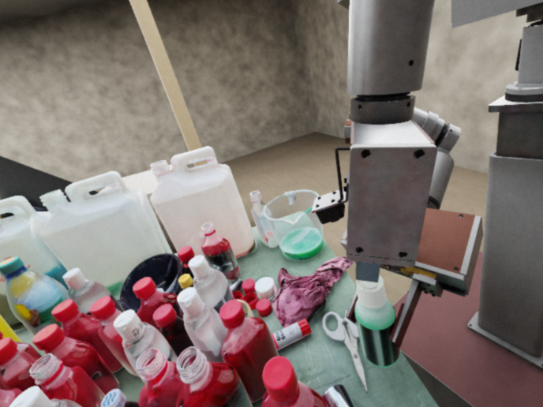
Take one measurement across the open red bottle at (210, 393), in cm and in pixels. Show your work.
Real size ≈ 8.2 cm
Edges: (179, 393), (247, 393)
Size in pixels = 247 − 179 = 68 px
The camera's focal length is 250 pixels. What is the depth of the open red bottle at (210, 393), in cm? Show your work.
Distance = focal length × real size ÷ size in pixels = 250 × 8.2 ÷ 68 = 30.1 cm
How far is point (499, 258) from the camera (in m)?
0.64
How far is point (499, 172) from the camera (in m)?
0.56
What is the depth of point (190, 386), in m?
0.28
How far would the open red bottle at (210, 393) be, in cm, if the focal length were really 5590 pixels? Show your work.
Distance = focal length × real size ÷ size in pixels = 5590 × 8.2 ÷ 68 = 674.1 cm
